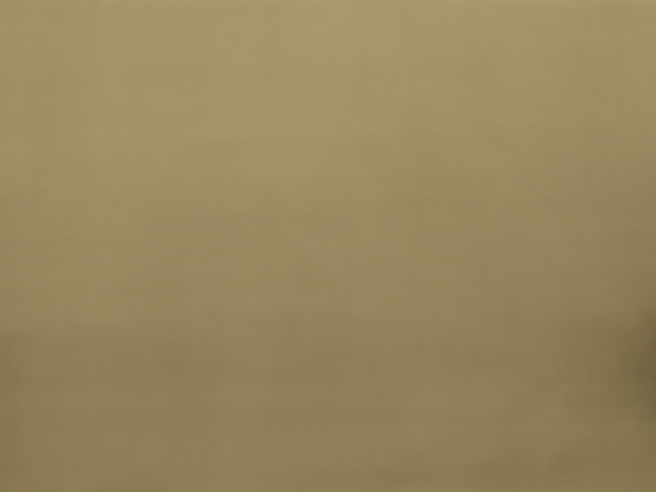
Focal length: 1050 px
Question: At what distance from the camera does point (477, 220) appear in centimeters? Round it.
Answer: 6 centimetres

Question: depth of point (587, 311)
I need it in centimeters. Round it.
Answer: 7 centimetres

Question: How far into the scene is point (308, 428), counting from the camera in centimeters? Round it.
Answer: 7 centimetres

